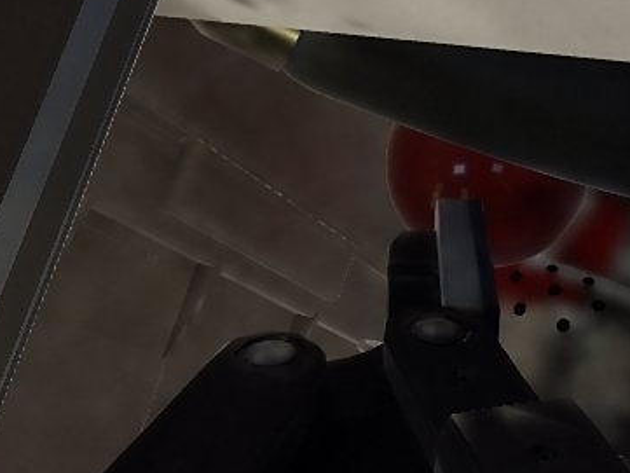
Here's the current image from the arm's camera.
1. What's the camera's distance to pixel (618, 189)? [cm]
14.0 centimetres
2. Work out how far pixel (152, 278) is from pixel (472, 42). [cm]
11.1 centimetres
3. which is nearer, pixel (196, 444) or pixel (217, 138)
pixel (196, 444)
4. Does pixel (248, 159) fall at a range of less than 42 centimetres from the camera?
yes
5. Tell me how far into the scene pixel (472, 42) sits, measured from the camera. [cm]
10.4 centimetres
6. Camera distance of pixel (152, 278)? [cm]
20.3 centimetres
